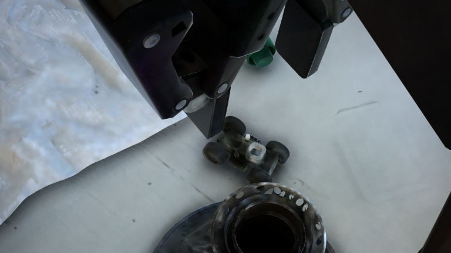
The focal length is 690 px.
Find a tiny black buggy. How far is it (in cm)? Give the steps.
Position in the image: (252, 157)
Endpoints: (217, 137), (274, 169)
Apparent size = √((274 − 217)² + (169 − 137)²) = 65 px
Real size ≈ 3.2 cm
Distance from the camera = focal length × real size ÷ apparent size = 690 × 3.2 ÷ 65 = 34.0 cm
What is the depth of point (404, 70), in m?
0.108
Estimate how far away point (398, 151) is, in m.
0.359
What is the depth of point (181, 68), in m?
0.234
